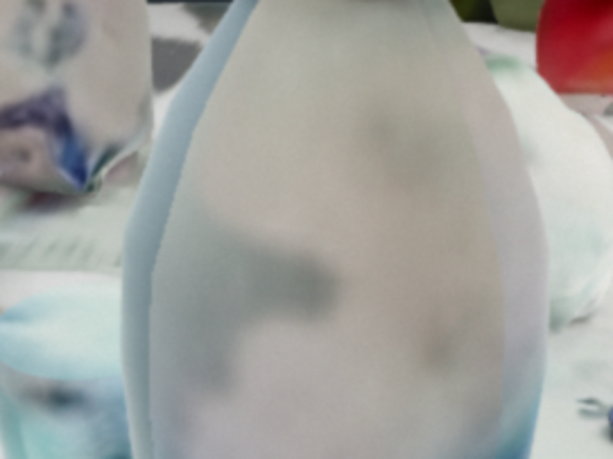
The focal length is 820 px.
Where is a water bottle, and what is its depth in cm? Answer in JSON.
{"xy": [292, 286], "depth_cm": 9.6}
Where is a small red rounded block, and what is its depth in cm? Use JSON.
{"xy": [580, 44], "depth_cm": 81.1}
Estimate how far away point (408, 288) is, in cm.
9.7
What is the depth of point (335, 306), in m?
0.10
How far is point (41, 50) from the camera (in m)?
0.48
